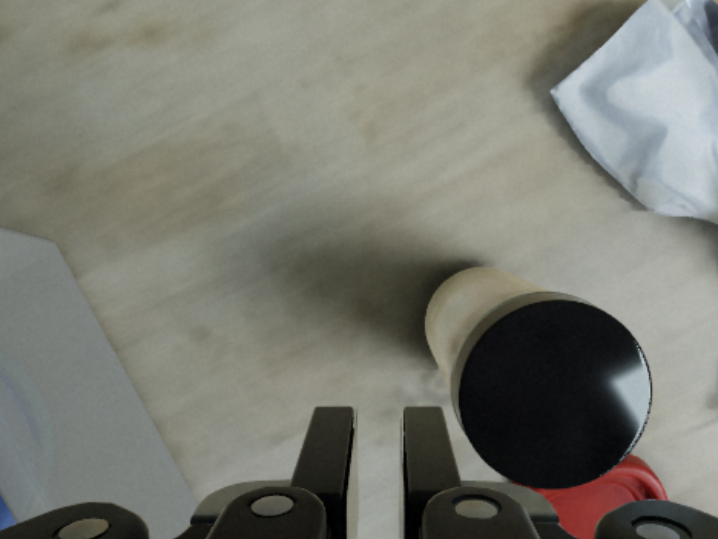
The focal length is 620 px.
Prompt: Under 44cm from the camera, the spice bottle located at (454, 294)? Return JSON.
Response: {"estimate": true}

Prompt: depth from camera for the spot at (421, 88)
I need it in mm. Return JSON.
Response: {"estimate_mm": 249}

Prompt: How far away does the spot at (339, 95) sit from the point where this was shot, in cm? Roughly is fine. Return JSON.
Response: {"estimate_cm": 25}

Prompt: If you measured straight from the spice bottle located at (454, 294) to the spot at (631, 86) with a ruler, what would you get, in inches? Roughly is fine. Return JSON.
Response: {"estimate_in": 4}

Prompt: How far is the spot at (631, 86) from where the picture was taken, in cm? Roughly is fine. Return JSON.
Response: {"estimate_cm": 23}

